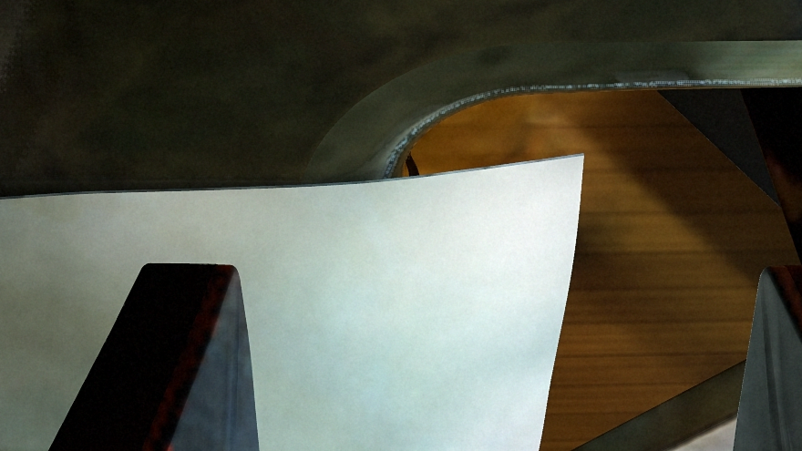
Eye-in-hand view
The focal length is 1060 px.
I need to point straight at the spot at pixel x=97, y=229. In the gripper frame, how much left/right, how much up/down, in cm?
Left 7.6 cm, down 5.5 cm
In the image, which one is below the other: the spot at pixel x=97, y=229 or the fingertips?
The fingertips
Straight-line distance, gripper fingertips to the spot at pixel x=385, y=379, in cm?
Around 17.6 cm
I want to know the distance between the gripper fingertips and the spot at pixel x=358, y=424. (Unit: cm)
Around 19.1 cm
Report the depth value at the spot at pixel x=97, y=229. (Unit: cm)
Around 21.4 cm
